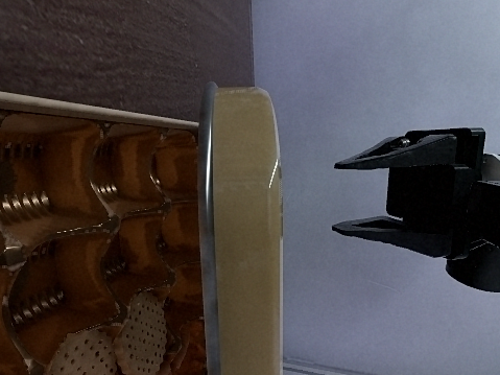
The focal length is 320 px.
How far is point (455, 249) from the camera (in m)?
0.25
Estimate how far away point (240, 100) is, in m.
0.05
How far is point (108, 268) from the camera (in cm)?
18.3
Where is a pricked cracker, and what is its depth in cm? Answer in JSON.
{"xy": [148, 328], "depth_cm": 17.8}
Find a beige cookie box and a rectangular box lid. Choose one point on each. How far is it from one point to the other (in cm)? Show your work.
Beige cookie box: at (30, 102), depth ≈ 8.6 cm
Rectangular box lid: at (239, 210), depth ≈ 4.4 cm
Difference in the image plane ≈ 6.5 cm
Depth difference = 8.6 − 4.4 = 4.2 cm
Distance = √(difference in the image plane² + depth difference²) = √(6.5² + 4.2²) = 7.7 cm
